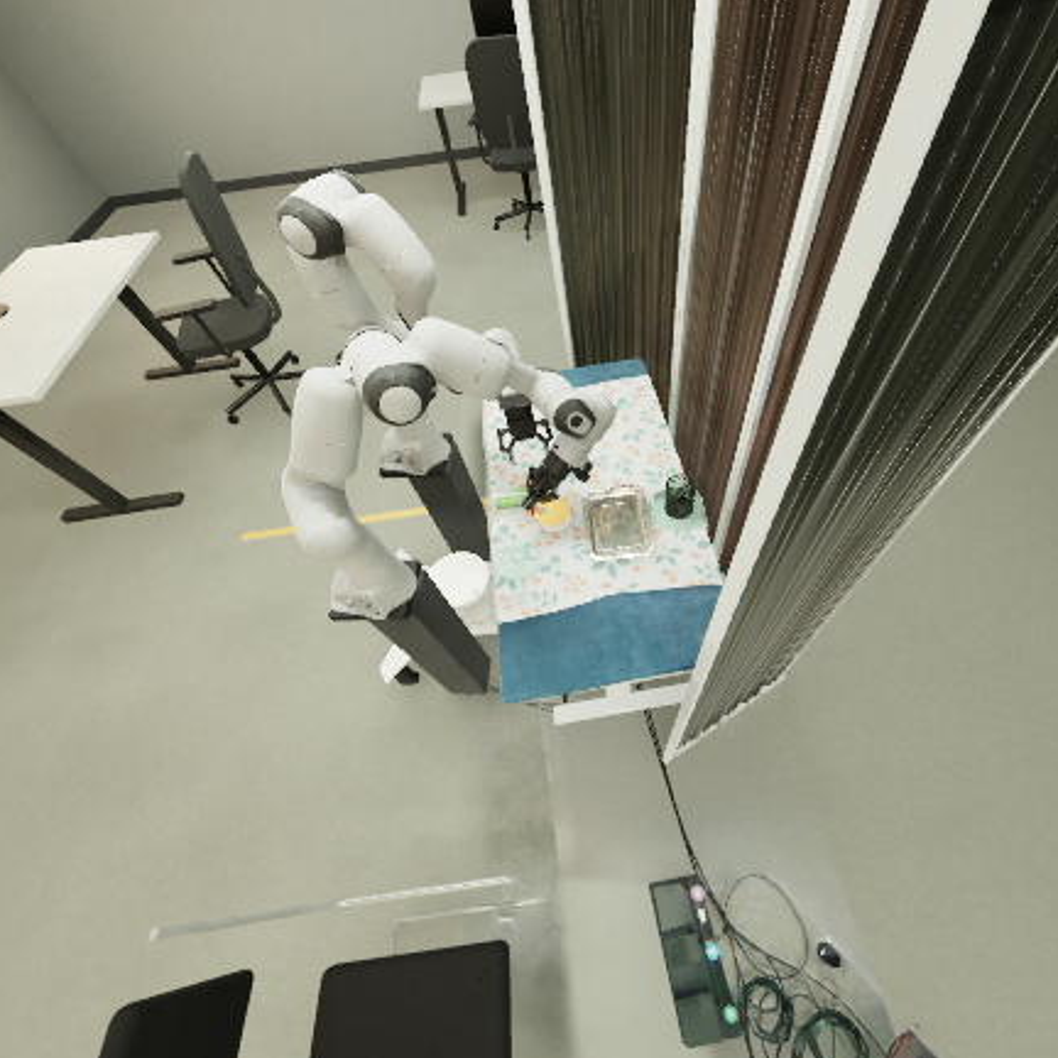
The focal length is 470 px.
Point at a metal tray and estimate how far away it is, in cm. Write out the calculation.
Position in the image: (615, 532)
Opposite edges: (585, 526), (651, 518)
Size in pixels = √((651 - 585)² + (526 - 518)²) = 66 px
Real size ≈ 18.8 cm
Depth = focal length · real size / size in pixels = 470 · 18.8 / 66 = 133.9 cm
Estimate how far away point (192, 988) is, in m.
0.81
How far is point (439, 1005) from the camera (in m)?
0.99
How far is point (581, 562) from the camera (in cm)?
127.6
